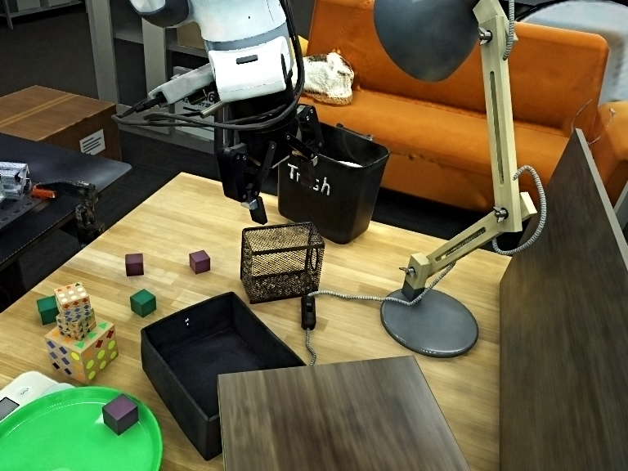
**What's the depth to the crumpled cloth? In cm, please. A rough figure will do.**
248 centimeters

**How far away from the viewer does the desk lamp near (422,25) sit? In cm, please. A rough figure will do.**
63 centimeters

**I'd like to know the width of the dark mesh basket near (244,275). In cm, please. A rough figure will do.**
13 centimeters

